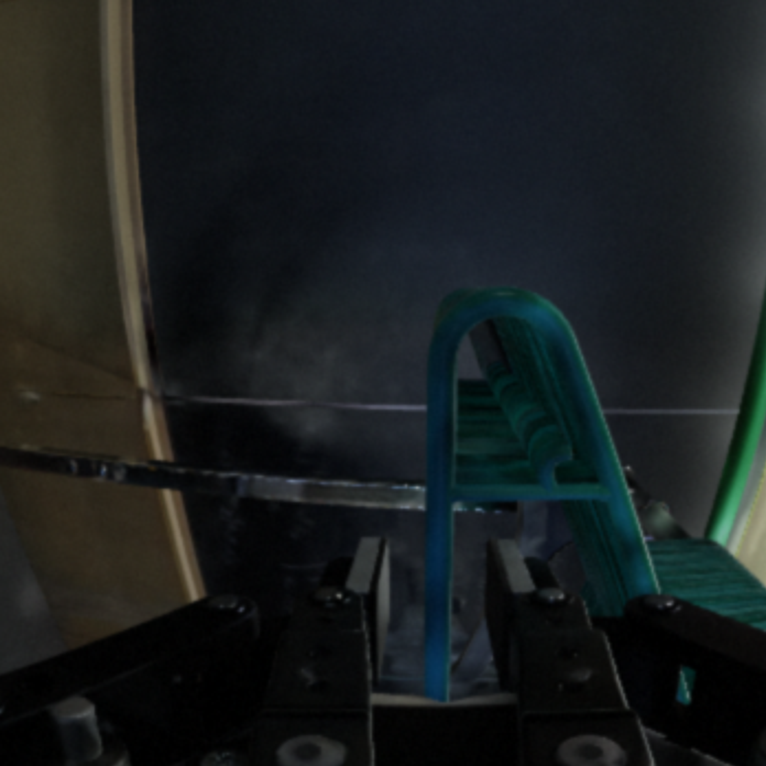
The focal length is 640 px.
How much approach distance remains between the fingertips and the teal hanger seen at (591, 417), in millimeters? Digits only.
Answer: 40
lateral delta fingertips to the teal hanger seen at (591, 417)
I need it in millimeters. Digits only. Count right as positive.
Answer: +48
What's the move from fingertips to the surface at (716, 608), per gripper axis, in millimeters? Digits only. Count right and down and forward as positive.
Answer: +170, +101, +179
